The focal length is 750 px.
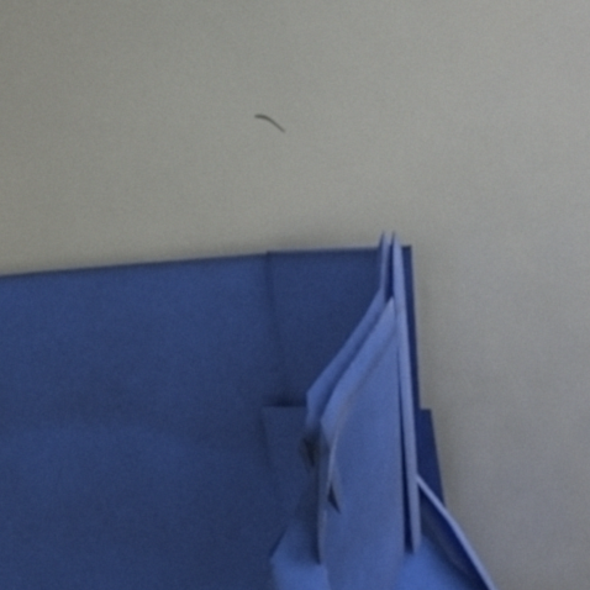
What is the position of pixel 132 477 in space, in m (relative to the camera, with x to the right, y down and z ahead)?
(-0.081, 0.091, 0.369)

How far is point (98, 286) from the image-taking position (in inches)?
14.79

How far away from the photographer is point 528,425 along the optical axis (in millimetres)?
290

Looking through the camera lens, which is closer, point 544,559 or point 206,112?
point 544,559

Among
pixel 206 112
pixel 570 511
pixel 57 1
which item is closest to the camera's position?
pixel 570 511

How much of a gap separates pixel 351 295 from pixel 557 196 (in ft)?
0.285

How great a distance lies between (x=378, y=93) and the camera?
1.035 feet

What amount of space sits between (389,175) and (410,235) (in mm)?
26

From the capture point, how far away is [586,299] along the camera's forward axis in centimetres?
28.0

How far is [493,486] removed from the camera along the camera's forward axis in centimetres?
29.6

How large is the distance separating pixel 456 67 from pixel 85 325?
0.703 ft

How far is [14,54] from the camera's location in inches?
15.85

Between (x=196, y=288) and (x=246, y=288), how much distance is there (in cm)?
2.7

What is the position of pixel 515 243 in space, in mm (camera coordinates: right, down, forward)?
(86, -20, 291)

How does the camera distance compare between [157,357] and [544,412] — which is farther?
[157,357]

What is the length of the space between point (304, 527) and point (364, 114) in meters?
0.222

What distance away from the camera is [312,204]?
329mm

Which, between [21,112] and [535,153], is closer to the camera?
[535,153]

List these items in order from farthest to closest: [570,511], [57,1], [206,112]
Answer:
1. [57,1]
2. [206,112]
3. [570,511]

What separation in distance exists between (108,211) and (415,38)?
170 mm

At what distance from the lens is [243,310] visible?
33.8 cm

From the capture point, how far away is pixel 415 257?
1.015 ft

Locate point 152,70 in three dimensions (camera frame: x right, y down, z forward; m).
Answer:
(-0.067, -0.106, 0.365)
